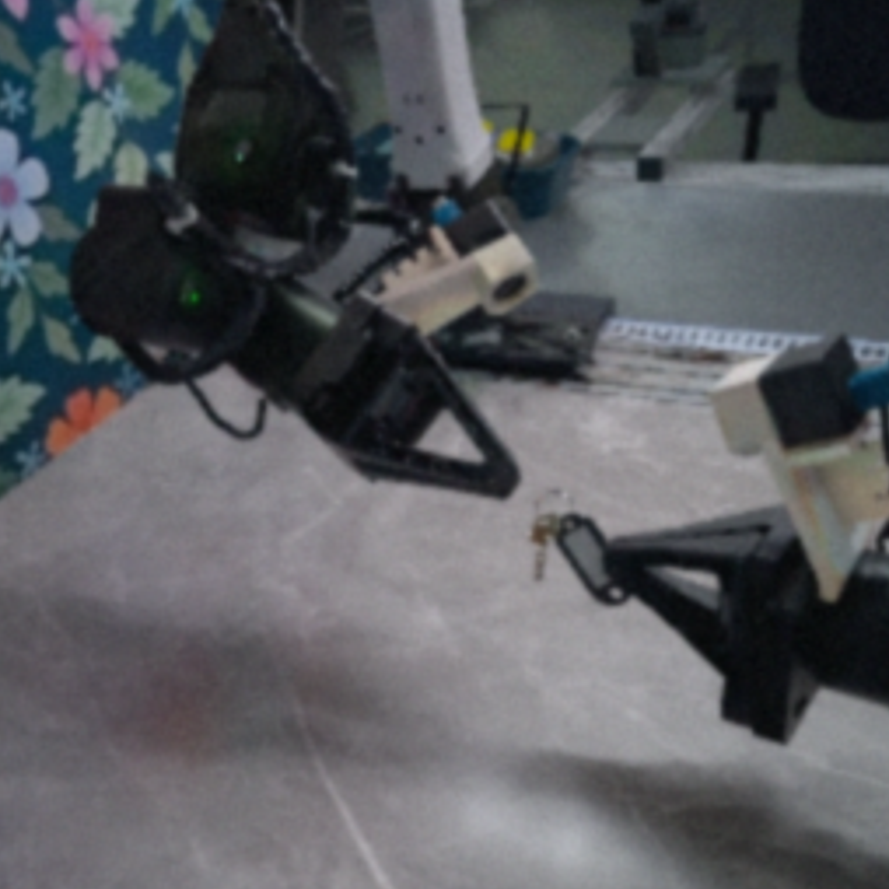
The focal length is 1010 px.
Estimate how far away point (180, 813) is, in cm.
47.6
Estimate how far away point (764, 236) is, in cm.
102.7
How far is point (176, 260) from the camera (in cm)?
45.2
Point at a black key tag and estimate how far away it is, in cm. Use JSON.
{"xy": [572, 547], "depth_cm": 47.6}
